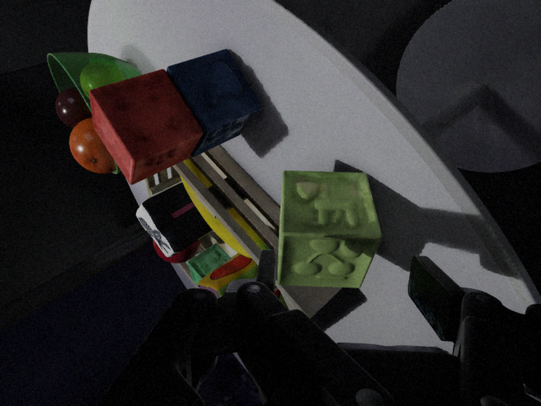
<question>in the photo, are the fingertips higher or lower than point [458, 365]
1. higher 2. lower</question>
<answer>1</answer>
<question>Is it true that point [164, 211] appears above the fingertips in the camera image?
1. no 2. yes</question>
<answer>2</answer>
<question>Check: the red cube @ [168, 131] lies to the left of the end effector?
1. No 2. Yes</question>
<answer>2</answer>
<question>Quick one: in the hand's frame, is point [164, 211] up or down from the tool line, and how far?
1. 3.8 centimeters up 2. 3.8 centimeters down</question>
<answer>2</answer>
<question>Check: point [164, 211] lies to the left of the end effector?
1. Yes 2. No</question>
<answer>1</answer>
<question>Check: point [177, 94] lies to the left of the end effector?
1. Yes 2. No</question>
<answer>1</answer>
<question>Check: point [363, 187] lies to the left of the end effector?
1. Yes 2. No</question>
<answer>2</answer>
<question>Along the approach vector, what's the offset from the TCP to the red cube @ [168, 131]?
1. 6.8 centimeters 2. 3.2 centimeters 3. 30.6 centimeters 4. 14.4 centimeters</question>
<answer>1</answer>
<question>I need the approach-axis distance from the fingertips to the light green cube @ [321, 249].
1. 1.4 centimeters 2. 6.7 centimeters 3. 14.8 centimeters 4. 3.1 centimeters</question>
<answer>1</answer>
